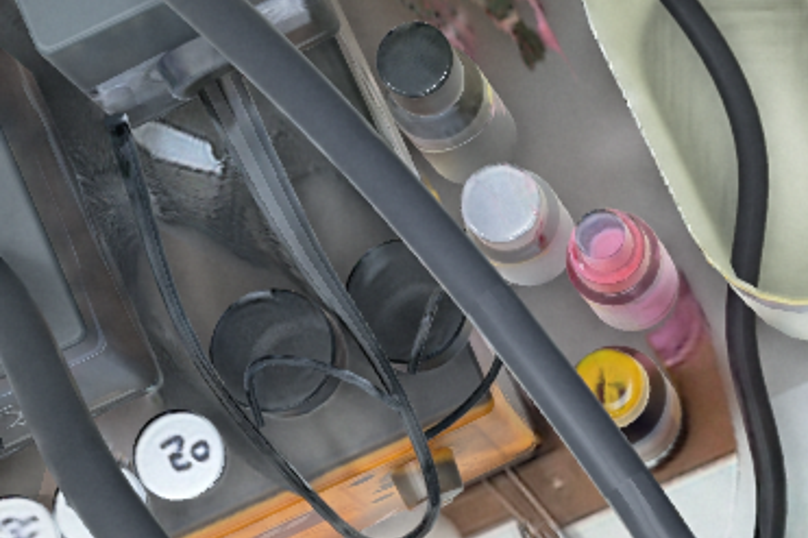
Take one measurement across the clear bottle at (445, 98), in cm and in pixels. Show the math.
Actual span: about 3.4 cm
Edge pixels: (404, 132), (480, 71)
Span in pixels = sqrt((480 - 404)^2 + (132 - 71)^2) = 97 px
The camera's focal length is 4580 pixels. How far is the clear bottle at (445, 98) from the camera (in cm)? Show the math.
Distance = focal length * actual span / span in pixels = 4580 * 3.4 / 97 = 160.5 cm
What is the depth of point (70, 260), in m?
1.444
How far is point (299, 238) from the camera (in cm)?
148.2
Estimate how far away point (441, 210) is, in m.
1.193
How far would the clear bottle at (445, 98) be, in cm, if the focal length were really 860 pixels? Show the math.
Distance = focal length * actual span / span in pixels = 860 * 3.4 / 97 = 30.1 cm
